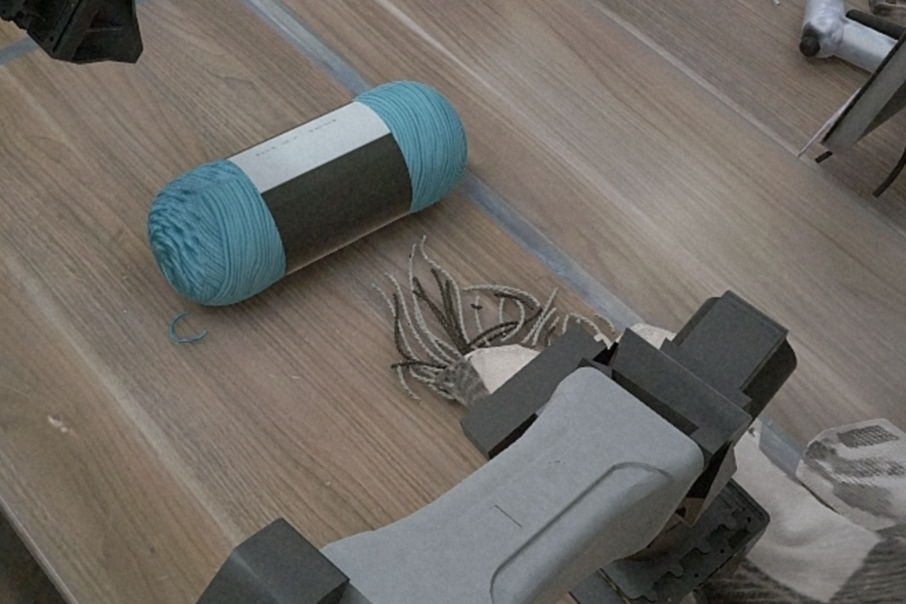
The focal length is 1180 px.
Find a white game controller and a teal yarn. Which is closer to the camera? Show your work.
White game controller: at (868, 47), depth ≈ 124.4 cm
Teal yarn: at (311, 193), depth ≈ 89.6 cm
Depths: 89.6 < 124.4
Closer: teal yarn
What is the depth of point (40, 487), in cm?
82.8
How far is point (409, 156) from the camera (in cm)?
93.3
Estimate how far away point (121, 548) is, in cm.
80.6
